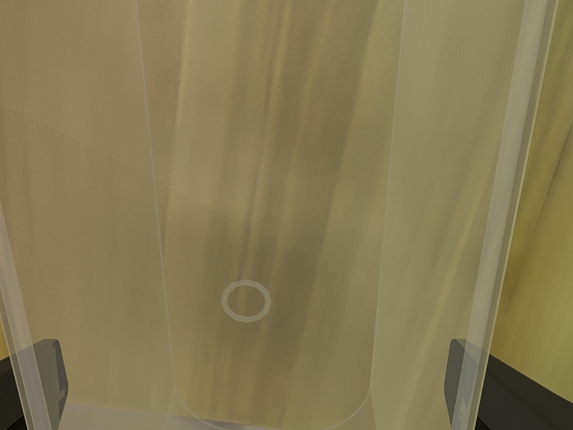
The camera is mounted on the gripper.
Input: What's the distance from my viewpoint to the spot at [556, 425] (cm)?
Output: 7.6 centimeters.
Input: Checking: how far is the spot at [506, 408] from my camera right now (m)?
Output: 0.090 meters.
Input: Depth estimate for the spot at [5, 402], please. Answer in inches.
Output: 3.8 inches.
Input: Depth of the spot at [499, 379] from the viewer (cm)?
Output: 9.3 centimeters.
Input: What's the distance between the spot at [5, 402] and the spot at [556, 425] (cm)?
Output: 8.7 centimeters.
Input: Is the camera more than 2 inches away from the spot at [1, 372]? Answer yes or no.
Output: Yes.
